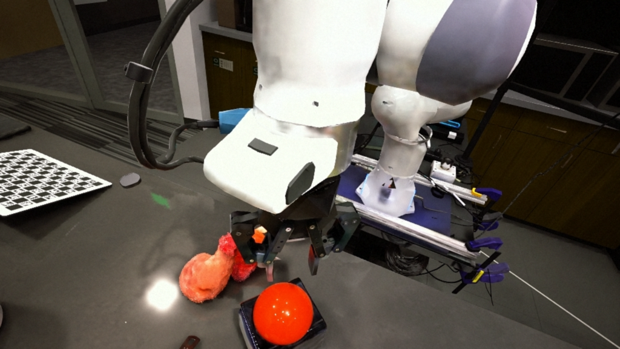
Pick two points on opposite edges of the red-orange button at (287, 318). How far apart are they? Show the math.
True span ≈ 12.1 cm
Edge pixels: (242, 335), (317, 308)
Span in the image = √((317 - 242)² + (335 - 308)²) = 80 px
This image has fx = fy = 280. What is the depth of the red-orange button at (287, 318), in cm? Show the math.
Depth = focal length × true span / span in the image = 280 × 12.1 / 80 = 42.4 cm
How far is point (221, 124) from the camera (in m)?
0.279
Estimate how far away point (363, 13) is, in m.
0.157
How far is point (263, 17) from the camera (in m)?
0.165
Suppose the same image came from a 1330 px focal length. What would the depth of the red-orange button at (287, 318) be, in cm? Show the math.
Depth = focal length × true span / span in the image = 1330 × 12.1 / 80 = 201.2 cm
